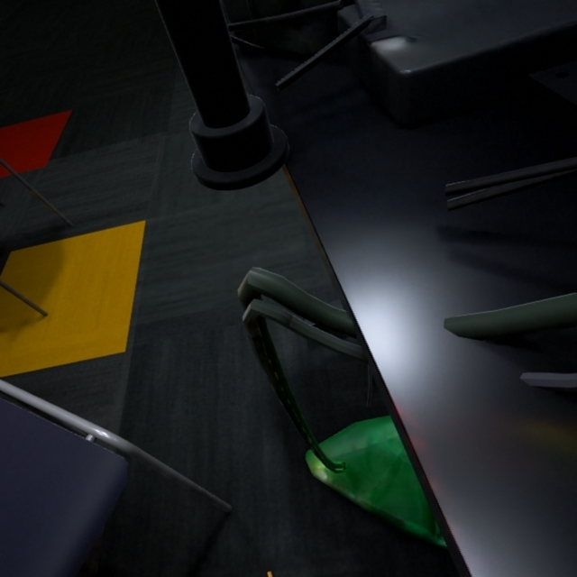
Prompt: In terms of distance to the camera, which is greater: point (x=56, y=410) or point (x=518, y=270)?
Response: I'd go with point (x=56, y=410).

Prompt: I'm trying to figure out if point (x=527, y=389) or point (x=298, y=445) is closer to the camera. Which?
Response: Point (x=527, y=389) is closest.

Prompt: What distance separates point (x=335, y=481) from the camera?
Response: Approximately 35.5 inches.

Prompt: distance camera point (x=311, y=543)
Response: 34.3 inches, roughly.

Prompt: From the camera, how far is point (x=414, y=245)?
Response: 7.3 inches, roughly.

